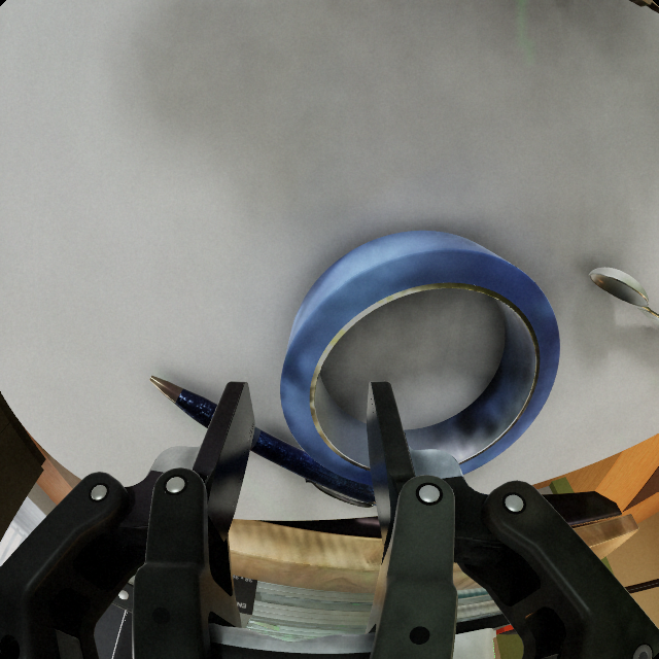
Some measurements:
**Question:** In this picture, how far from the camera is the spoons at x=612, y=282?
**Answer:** 0.094 meters

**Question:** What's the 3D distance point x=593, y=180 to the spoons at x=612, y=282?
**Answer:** 0.043 meters

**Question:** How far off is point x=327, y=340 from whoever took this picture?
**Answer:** 0.083 meters

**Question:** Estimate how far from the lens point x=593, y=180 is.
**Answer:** 0.080 meters

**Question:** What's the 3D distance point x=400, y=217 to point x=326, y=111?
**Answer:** 0.039 meters

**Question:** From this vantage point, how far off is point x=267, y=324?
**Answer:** 0.109 meters

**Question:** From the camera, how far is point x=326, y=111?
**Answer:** 0.077 meters

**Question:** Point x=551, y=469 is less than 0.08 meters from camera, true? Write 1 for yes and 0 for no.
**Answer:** 0

